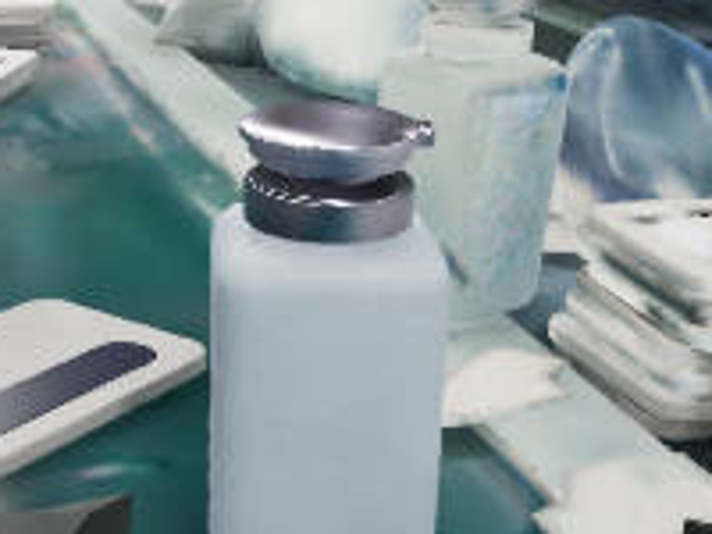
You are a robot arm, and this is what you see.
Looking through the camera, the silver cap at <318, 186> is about 31.0 centimeters away.
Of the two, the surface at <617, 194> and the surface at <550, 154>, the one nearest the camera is the surface at <550, 154>.
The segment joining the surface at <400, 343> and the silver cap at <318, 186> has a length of 3.9 centimeters.
